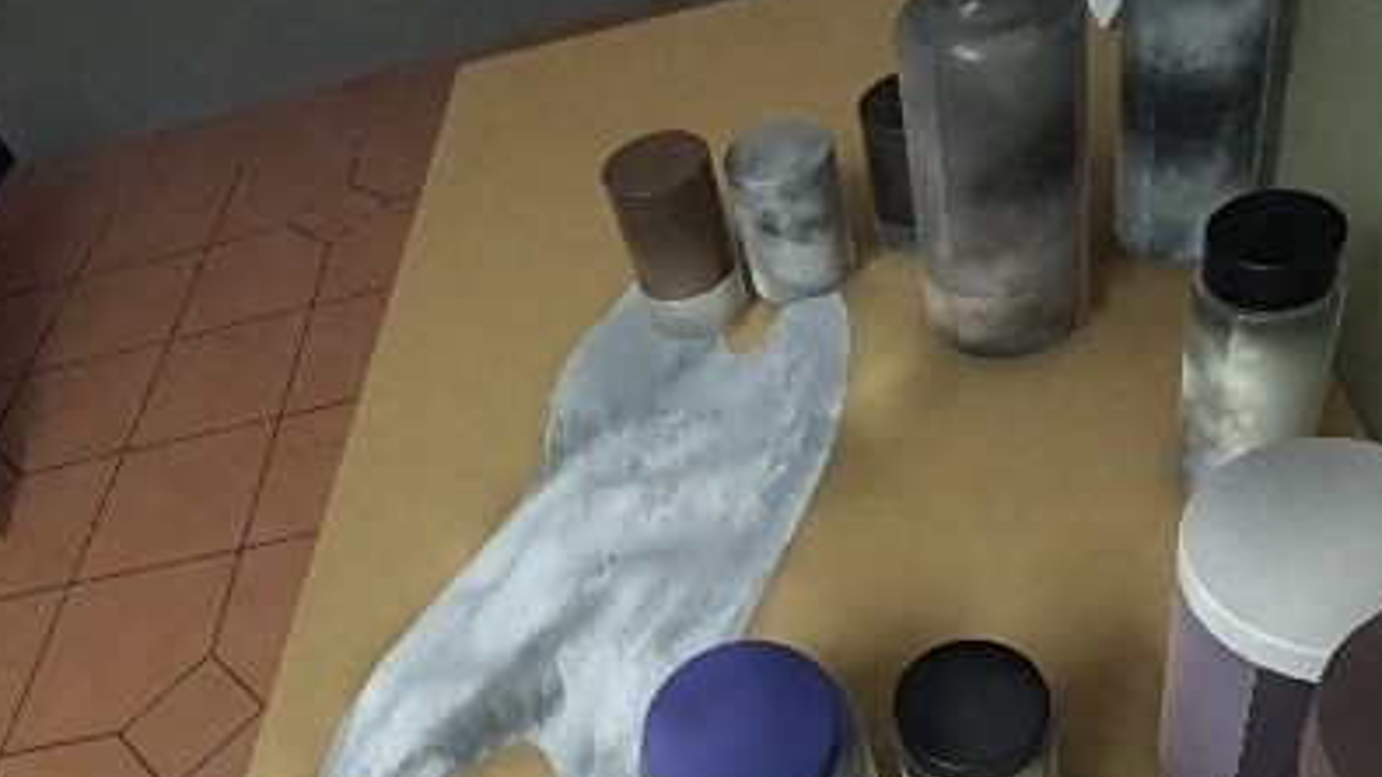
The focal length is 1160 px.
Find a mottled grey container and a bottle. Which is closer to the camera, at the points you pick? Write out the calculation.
Mottled grey container: pixel (799, 246), depth ≈ 64.1 cm
Bottle: pixel (991, 194), depth ≈ 52.9 cm
Comparison: 52.9 < 64.1
Answer: bottle
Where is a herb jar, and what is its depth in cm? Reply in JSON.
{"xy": [1282, 330], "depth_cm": 42.8}
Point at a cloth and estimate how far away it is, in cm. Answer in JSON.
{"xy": [586, 652], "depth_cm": 52.9}
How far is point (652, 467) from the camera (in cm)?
60.6
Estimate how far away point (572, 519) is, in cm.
58.8
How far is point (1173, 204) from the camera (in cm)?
59.3
